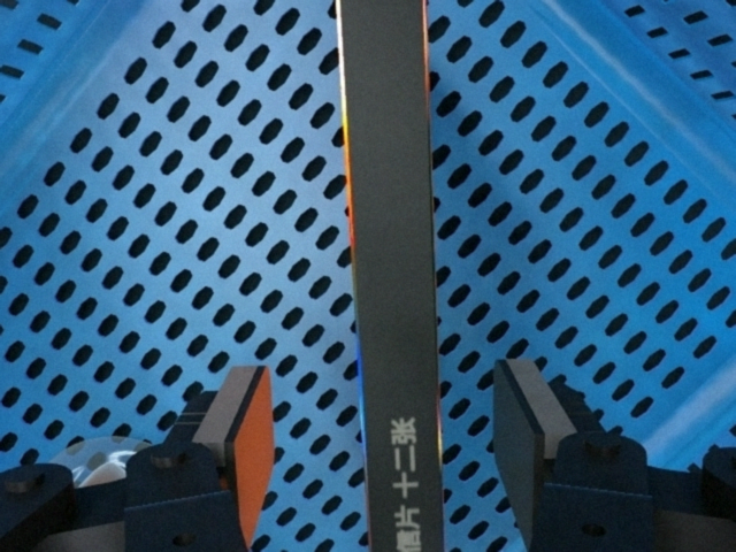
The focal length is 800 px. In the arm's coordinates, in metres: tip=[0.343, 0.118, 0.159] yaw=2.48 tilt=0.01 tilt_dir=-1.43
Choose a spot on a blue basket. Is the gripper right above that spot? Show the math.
Blue basket: at (41, 93)
Spot straight below the gripper: (380, 318)
Gap right in the picture ≈ -0.084 m
Gap up in the picture ≈ 0.064 m
Picture right, in the arm's axes = (cos(yaw), sin(yaw)) = (cos(2.48), sin(2.48)) = (-0.789, 0.614)
Picture up, in the arm's axes = (-sin(yaw), cos(yaw)) = (-0.614, -0.789)
Move = gap right × picture right + gap up × picture up = -0.084 × (-0.789, 0.614) + 0.064 × (-0.614, -0.789) = (0.027, -0.102) m
Goal = tip + move = (0.343, 0.118) + (0.027, -0.102) = (0.370, 0.016) m
Length of the move = √(0.027² + (-0.102)²) = 0.106 m
Lined up (within 0.02 m)? 0.106 ≥ 0.02, so no
